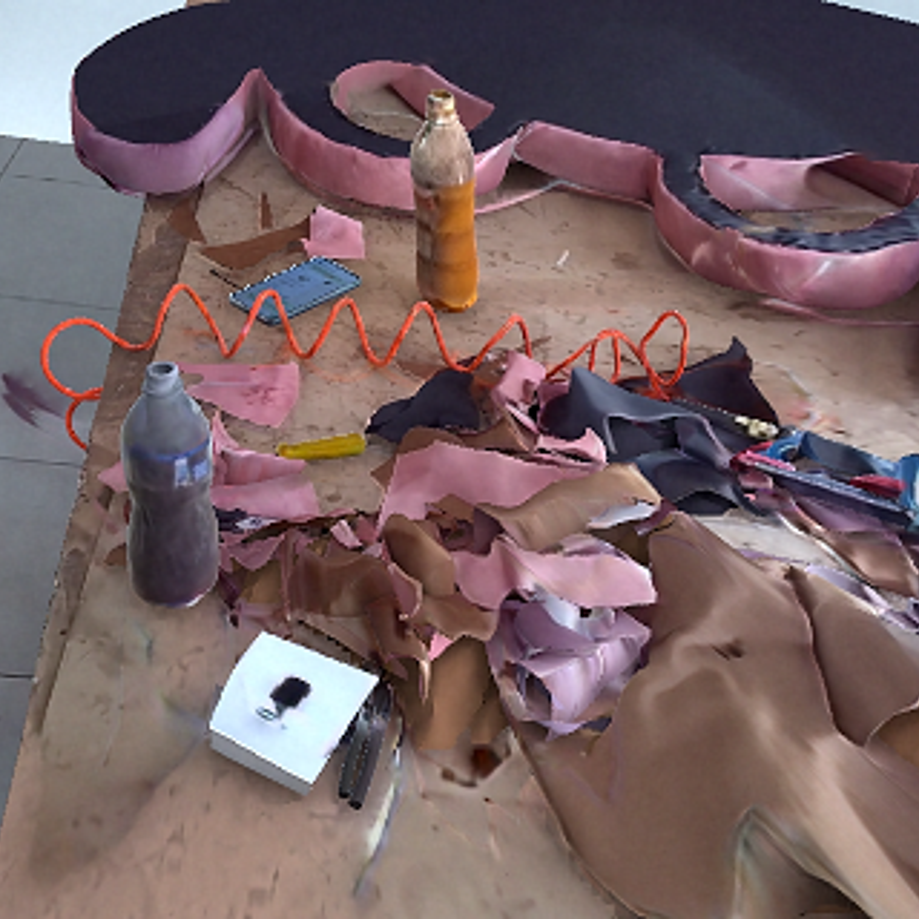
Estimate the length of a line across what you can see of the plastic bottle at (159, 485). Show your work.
Real size ~ 7.4 cm
Opposite edges: (126, 488), (211, 482)
Size in pixels = sqrt((211 - 126)**2 + (488 - 482)**2) = 85 px
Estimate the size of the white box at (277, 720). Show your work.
Real size ~ 11.3 cm
Opposite edges: (253, 769), (312, 652)
Size in pixels = sqrt((312 - 253)**2 + (769 - 652)**2) = 131 px
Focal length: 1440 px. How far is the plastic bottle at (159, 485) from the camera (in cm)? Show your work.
Depth = focal length * real size / size in pixels = 1440 * 7.4 / 85 = 125.4 cm
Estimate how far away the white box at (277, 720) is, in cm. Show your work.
Depth = focal length * real size / size in pixels = 1440 * 11.3 / 131 = 124.2 cm
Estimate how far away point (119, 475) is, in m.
1.450
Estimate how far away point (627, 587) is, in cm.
136.7
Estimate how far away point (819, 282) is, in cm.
192.4
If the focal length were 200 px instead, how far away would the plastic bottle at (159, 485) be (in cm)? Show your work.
Depth = focal length * real size / size in pixels = 200 * 7.4 / 85 = 17.4 cm
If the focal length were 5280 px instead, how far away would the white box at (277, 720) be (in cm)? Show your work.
Depth = focal length * real size / size in pixels = 5280 * 11.3 / 131 = 455.5 cm
